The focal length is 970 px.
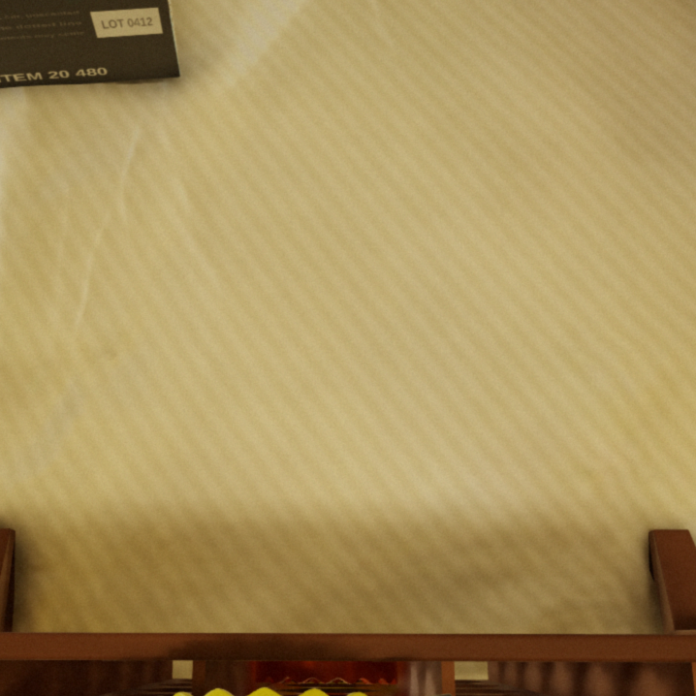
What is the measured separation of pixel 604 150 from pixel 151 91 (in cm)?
19.9

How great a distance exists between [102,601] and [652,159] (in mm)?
288

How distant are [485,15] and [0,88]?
0.218m

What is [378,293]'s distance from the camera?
400 mm

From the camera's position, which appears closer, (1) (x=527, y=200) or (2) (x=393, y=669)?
(2) (x=393, y=669)

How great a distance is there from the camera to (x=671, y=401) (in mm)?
391

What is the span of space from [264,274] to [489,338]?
3.80 inches

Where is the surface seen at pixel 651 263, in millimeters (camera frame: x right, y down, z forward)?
(125, -35, 401)

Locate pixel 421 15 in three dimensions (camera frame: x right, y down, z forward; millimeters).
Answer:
(33, -151, 437)

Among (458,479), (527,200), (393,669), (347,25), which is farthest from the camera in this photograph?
(347,25)

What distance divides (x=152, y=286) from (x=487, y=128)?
0.159 meters

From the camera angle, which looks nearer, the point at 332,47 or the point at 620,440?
the point at 620,440

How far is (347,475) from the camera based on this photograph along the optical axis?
1.244ft

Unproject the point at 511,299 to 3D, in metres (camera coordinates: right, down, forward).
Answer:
(0.067, -0.020, 0.398)

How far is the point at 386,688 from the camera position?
0.841 feet

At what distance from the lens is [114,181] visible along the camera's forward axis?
0.405 metres

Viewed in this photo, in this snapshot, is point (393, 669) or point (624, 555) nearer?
point (393, 669)

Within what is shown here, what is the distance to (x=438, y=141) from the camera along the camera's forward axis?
415 millimetres

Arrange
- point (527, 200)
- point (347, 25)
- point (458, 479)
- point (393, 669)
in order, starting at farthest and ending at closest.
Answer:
point (347, 25)
point (527, 200)
point (458, 479)
point (393, 669)

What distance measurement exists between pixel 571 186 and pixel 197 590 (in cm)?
22.4

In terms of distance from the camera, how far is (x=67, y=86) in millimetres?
420

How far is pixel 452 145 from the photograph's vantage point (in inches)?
16.32

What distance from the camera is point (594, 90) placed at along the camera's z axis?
0.422 m
